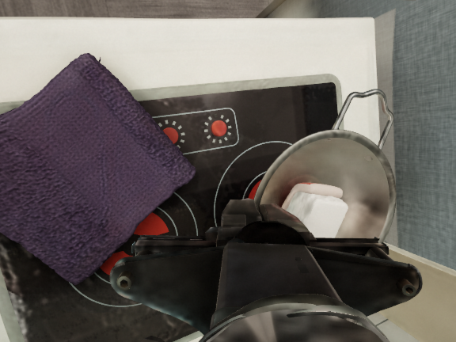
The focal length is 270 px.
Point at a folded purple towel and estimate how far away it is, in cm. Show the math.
Location: (56, 171)
Endpoints: (9, 110), (124, 243)
Apparent span = sqrt((124 - 9)**2 + (243 - 110)**2) = 176 px
Actual span ~ 9.5 cm
Distance from the camera = focal length * actual span / apparent span = 270 * 9.5 / 176 = 14.6 cm
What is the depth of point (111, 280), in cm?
8.6
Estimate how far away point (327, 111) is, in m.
0.237
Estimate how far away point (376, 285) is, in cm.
8.7
